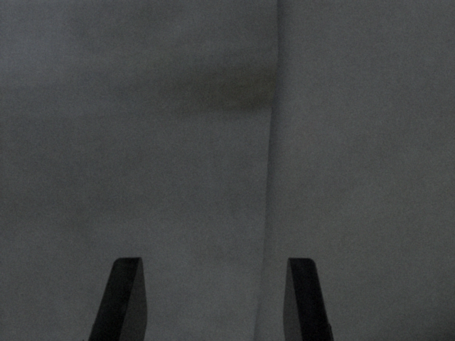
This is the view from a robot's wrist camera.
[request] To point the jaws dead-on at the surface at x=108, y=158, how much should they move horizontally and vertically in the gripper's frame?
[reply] Left 1.9 in / down 0.6 in
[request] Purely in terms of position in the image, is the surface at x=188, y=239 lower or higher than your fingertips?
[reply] Higher
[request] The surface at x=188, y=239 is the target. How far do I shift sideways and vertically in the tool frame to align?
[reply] Left 0.6 in / down 2.4 in
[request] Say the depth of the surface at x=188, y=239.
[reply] Around 10.3 in
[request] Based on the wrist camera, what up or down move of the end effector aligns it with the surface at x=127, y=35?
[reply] Up 1.5 in
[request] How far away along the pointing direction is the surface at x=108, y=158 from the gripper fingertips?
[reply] Around 4.1 in
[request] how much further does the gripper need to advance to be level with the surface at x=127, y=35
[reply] Around 4.0 in
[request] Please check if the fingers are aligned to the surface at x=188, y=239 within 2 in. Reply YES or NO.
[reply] NO
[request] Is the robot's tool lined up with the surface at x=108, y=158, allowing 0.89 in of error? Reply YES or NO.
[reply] NO
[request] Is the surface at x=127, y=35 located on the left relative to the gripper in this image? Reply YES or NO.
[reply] YES
